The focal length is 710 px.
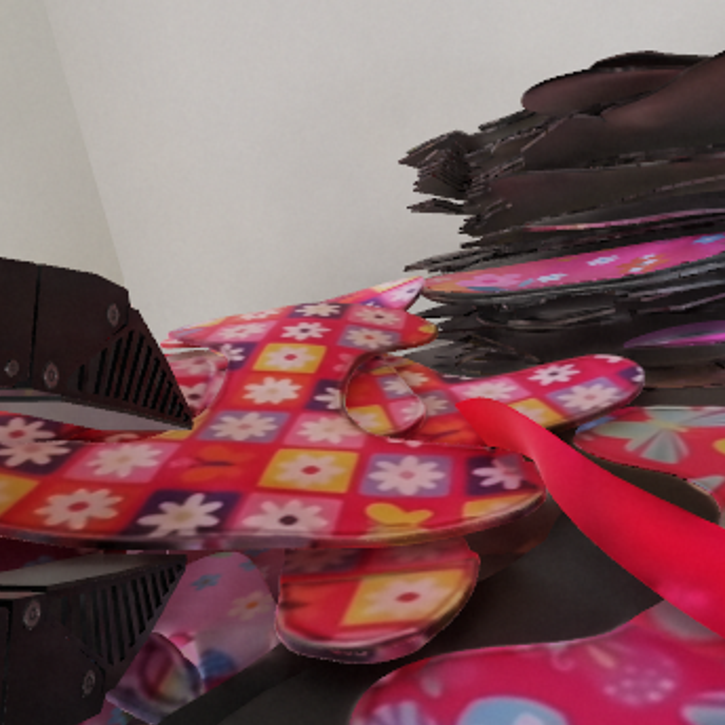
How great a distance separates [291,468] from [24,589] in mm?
91

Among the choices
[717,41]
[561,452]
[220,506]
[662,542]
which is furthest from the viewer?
[717,41]

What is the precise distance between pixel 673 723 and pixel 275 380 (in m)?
0.192

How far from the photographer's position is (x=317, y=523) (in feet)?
0.620

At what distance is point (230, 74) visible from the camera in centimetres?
144.1

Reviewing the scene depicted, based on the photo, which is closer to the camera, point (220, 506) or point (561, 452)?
point (561, 452)

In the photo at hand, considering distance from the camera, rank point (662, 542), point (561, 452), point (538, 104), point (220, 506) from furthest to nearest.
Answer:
point (538, 104) → point (220, 506) → point (561, 452) → point (662, 542)

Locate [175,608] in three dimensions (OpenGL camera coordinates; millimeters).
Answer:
(-54, -73, -209)

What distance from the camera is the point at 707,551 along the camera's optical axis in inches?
5.26

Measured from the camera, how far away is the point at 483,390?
11.14 inches

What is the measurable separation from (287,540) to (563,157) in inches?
12.12

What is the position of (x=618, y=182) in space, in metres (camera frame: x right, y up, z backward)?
(0.150, 0.105, -0.407)

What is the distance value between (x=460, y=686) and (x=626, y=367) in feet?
0.574

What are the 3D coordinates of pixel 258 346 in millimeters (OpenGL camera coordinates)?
(-44, 6, -304)

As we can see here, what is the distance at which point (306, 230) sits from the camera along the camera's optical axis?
139.7 centimetres

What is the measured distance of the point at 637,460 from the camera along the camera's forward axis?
0.216 meters

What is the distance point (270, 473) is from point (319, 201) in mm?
1176

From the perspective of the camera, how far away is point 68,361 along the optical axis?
5.71 inches

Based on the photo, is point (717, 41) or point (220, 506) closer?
point (220, 506)

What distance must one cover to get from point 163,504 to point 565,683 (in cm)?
11.9

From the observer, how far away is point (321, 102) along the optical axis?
125.9 centimetres

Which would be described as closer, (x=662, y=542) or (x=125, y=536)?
(x=662, y=542)

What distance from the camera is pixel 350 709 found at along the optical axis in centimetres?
13.7
